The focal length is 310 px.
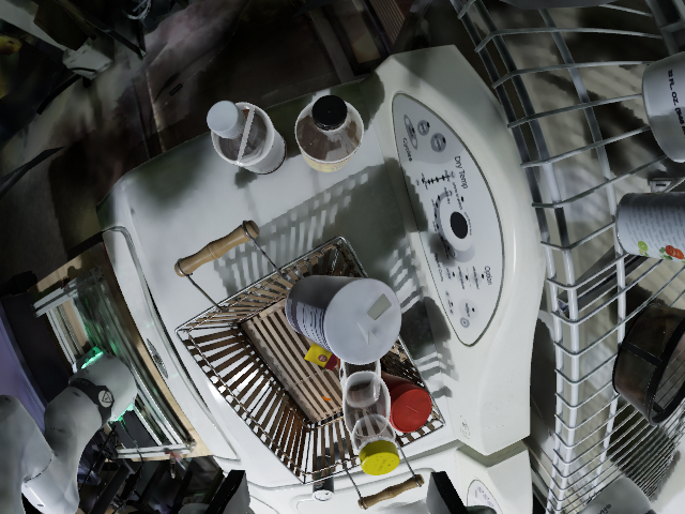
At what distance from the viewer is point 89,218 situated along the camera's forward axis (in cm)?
126.8

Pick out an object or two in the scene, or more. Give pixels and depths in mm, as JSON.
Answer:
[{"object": "white machine", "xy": [139, 292], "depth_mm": 466}, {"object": "slatted basket", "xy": [276, 350], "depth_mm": 461}, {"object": "canister", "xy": [367, 314], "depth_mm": 290}, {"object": "bottle", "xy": [332, 156], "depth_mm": 290}]

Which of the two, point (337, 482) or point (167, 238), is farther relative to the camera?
point (337, 482)

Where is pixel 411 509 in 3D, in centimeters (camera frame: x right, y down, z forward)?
(16.5, 60.3, 55.6)

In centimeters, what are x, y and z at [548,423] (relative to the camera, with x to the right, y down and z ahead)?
(70.7, 57.1, 79.0)

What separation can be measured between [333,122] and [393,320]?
0.194m

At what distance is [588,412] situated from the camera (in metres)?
0.554

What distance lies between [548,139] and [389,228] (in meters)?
0.378

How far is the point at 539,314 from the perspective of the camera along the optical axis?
729mm

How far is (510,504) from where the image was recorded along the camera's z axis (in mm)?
416

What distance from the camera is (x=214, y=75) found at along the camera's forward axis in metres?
1.196

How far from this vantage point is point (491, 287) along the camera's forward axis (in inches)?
13.39

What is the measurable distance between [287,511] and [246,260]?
59.3 centimetres

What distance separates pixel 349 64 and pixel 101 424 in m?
1.511

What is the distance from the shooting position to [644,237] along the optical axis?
0.117 meters

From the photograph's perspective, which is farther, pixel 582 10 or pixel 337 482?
pixel 337 482

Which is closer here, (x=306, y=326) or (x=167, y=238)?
(x=306, y=326)

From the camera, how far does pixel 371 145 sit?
425 mm
